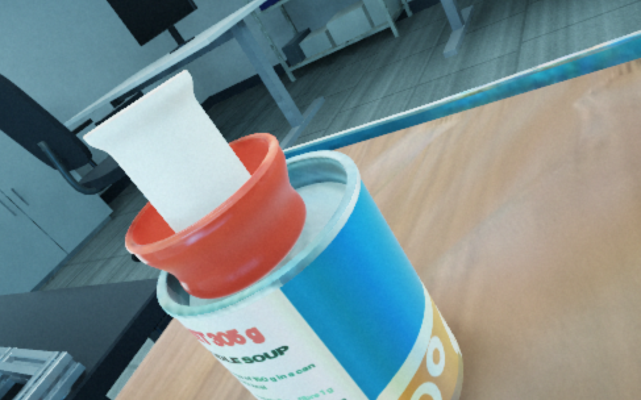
<question>Give me the depth of the white cylinder at (x=198, y=159).
a: 23 millimeters
b: 11 millimeters
c: 105 millimeters
d: 49 millimeters</question>
<answer>c</answer>
<question>camera-to-surface at (x=92, y=336) minus camera-to-red cup at (x=221, y=237)?
a: 467 millimeters
b: 271 millimeters</question>
<answer>b</answer>
<question>How much is the distance from the red cup at (x=221, y=237) to the white cylinder at (x=198, y=159)?
a: 20 millimeters
b: 9 millimeters</question>
<answer>a</answer>
<question>What is the depth value of the surface at (x=148, y=117)?
a: 98 millimeters
b: 20 millimeters
c: 44 millimeters</question>
<answer>a</answer>
<question>What distance separates the surface at (x=148, y=117) from the surface at (x=92, y=336)?
a: 540 millimeters
b: 339 millimeters</question>
<answer>b</answer>
<question>Need depth of the surface at (x=216, y=334) from the camera.
a: 107 millimeters
b: 28 millimeters
c: 211 millimeters
d: 54 millimeters</question>
<answer>a</answer>
